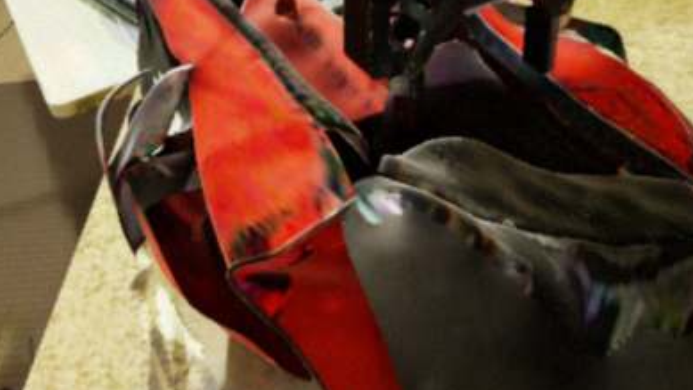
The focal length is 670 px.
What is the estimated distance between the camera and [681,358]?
0.799 feet

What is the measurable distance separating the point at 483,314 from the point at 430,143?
3.59 inches

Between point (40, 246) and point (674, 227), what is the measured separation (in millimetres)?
1756

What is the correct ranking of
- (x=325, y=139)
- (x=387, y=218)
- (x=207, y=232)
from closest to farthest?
1. (x=387, y=218)
2. (x=325, y=139)
3. (x=207, y=232)

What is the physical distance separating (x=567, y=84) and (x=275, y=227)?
281 millimetres

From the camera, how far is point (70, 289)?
474mm

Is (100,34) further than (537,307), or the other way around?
(100,34)

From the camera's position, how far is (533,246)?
237mm

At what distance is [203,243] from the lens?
41.1 centimetres

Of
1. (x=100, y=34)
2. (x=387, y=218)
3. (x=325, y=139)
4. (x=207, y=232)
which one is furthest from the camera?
(x=100, y=34)

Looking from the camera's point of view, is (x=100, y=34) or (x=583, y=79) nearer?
(x=583, y=79)

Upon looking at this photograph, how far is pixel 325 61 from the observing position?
0.431 m

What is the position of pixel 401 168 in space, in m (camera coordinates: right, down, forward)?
(0.020, -0.010, 0.244)

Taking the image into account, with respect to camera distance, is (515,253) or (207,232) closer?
(515,253)

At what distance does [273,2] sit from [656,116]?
0.269 meters

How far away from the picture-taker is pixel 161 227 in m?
0.348

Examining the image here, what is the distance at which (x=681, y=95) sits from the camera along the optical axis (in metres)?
0.558

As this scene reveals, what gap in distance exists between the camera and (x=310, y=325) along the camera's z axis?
0.845 ft

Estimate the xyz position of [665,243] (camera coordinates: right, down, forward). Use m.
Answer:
(0.132, 0.020, 0.273)

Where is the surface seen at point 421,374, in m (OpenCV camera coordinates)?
(0.025, 0.059, 0.218)

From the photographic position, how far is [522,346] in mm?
215

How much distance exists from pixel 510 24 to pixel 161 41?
24.5cm

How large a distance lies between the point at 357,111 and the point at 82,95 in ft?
2.012
